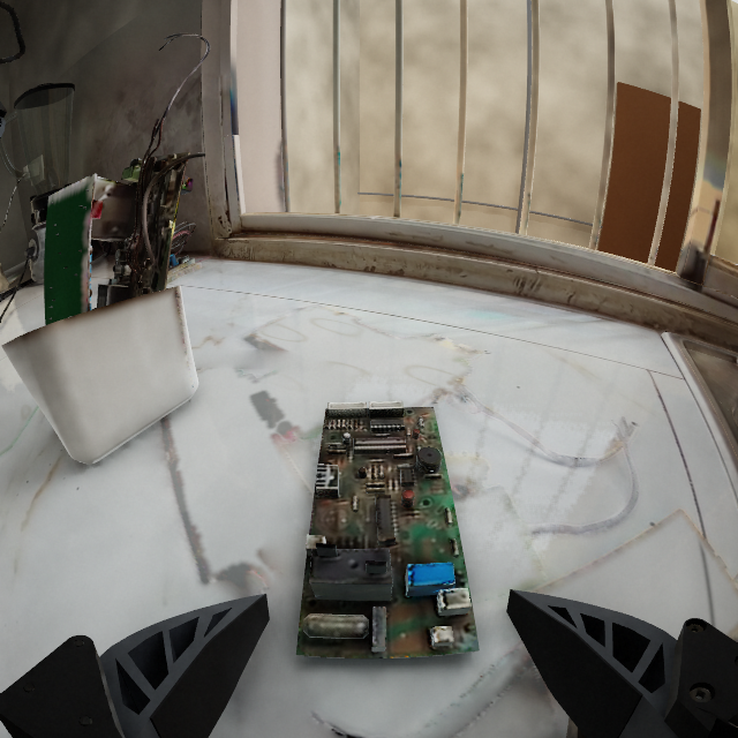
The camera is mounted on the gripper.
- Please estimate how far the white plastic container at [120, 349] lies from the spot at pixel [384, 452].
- About 15.9 cm
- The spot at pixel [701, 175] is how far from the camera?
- About 25.1 cm
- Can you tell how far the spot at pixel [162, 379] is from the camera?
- About 20.5 cm
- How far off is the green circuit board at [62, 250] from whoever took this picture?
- About 16.5 cm
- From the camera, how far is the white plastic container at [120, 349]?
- About 17.5 cm
